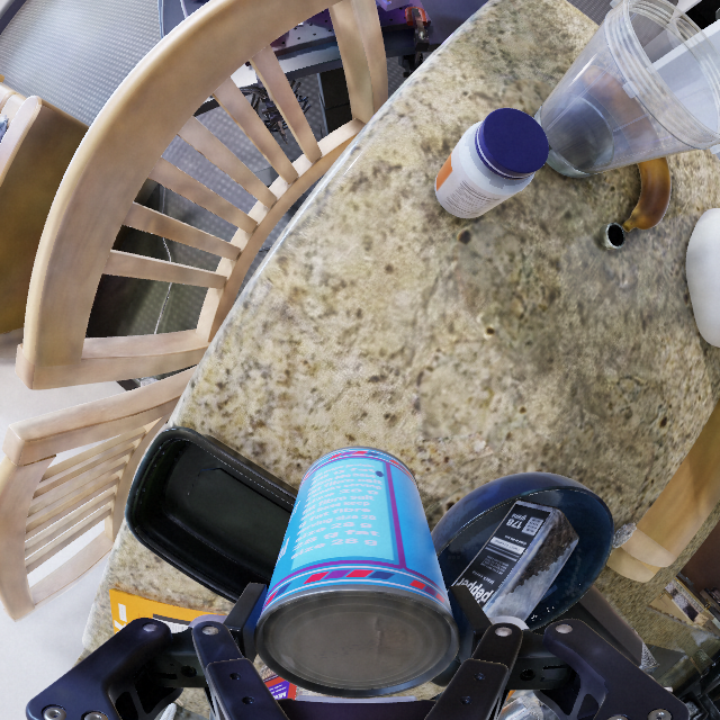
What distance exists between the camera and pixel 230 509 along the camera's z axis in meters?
0.30

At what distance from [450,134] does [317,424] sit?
0.26 meters

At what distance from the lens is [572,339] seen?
0.909ft

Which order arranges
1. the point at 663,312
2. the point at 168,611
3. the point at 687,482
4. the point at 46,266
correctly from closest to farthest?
the point at 46,266, the point at 663,312, the point at 168,611, the point at 687,482

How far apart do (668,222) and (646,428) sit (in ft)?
0.70

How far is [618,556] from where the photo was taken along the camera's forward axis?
0.44m

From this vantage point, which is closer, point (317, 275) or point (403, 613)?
point (403, 613)

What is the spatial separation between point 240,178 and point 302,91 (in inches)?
41.09

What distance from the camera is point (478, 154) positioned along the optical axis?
165 millimetres

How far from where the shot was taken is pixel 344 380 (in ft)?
0.93

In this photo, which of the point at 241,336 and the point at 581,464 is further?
the point at 581,464

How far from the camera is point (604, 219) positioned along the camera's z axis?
0.26 metres

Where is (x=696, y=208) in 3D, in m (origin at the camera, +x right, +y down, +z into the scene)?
(0.366, -0.164, 0.250)

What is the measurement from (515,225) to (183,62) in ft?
0.95

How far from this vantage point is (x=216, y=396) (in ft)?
0.94

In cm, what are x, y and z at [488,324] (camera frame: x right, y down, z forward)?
(10.2, -2.8, 27.5)

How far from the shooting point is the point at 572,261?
0.870ft
